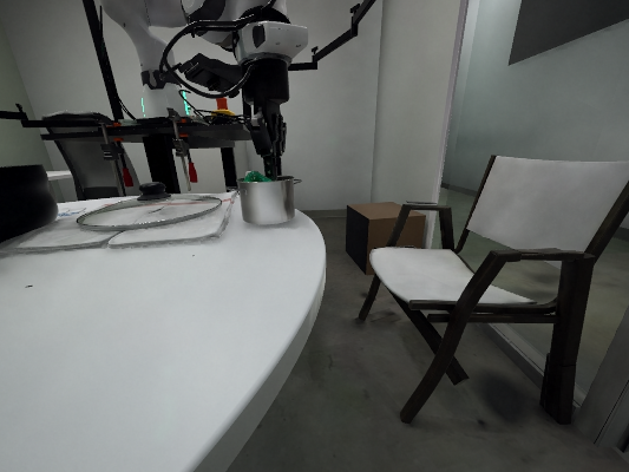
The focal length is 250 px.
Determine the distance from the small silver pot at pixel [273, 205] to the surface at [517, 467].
Approx. 93.4 centimeters
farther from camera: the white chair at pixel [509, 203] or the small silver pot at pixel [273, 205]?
The white chair
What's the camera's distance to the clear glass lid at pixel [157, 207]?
Approx. 39.0 centimeters
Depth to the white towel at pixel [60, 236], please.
Approx. 31.8 centimeters
